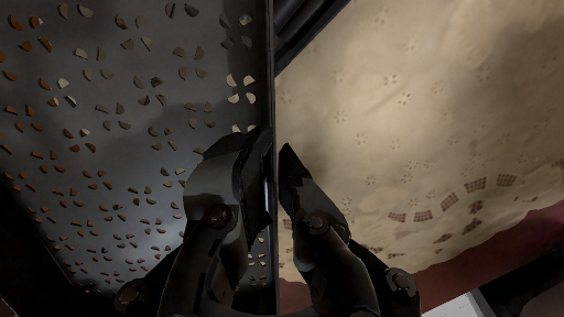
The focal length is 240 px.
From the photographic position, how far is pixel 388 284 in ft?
0.246

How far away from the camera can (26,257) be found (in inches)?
6.18

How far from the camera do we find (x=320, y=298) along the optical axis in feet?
0.263

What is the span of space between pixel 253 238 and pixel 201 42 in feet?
0.318

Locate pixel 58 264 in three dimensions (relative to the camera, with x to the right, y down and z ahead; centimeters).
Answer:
(-16.3, 7.8, 17.6)

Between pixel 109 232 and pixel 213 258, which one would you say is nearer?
pixel 213 258

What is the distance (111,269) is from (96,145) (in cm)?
10.6

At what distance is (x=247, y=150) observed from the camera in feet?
0.295

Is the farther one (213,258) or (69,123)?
(69,123)

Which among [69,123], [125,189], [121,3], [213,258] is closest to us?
[213,258]

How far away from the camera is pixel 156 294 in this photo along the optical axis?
74 mm

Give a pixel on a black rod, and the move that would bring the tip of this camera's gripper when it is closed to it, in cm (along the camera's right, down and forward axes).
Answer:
(311,9), offset (2.1, -8.6, 1.0)

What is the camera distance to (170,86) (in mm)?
118

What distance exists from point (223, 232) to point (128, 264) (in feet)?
0.505

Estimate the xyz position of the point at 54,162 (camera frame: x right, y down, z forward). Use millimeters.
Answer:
(-128, 2, 135)

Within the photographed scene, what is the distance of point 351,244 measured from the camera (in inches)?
3.53

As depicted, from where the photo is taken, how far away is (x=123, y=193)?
147 mm

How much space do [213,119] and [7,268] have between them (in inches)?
6.24
